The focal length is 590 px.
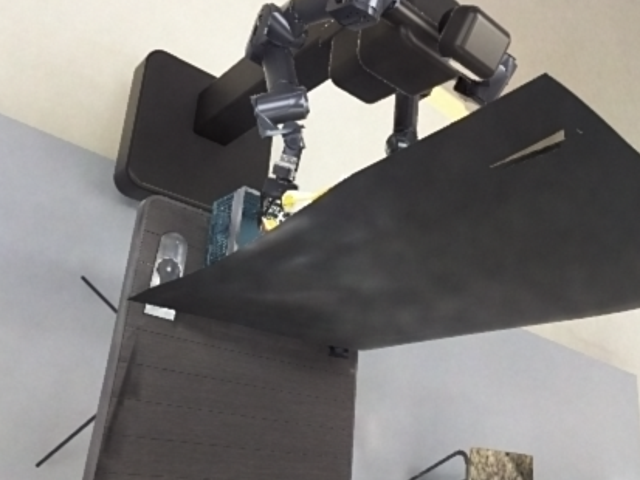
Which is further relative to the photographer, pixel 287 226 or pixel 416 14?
pixel 416 14

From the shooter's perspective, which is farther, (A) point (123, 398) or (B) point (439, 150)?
(A) point (123, 398)

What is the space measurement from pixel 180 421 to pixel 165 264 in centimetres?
38.7

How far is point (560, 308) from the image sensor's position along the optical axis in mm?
1234

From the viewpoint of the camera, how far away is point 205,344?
1.50 metres

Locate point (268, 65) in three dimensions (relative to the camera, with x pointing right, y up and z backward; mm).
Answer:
(-124, 421, -1447)

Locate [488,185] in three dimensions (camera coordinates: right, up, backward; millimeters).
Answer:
(224, 73, -783)

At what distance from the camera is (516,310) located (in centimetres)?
126.0

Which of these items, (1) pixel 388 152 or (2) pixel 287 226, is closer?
(2) pixel 287 226

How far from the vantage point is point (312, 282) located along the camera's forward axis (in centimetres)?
112.6

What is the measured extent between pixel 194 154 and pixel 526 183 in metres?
1.64

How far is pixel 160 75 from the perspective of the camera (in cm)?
219.6

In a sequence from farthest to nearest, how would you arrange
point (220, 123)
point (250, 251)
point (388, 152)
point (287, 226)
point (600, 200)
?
point (220, 123)
point (388, 152)
point (250, 251)
point (287, 226)
point (600, 200)

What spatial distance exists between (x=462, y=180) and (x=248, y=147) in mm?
1702

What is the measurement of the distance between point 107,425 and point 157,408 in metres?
0.12

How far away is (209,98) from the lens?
218.6cm

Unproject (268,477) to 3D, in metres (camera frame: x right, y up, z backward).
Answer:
(-0.135, -0.625, -1.523)

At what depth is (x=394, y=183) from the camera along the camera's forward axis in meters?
0.80

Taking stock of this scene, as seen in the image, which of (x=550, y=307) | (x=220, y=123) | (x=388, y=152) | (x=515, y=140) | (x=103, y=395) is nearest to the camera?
(x=515, y=140)

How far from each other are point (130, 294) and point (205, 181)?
890mm

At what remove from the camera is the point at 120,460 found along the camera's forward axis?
129.2 centimetres

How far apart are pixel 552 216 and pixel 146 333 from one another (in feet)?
3.17

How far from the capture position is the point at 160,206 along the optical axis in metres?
1.50
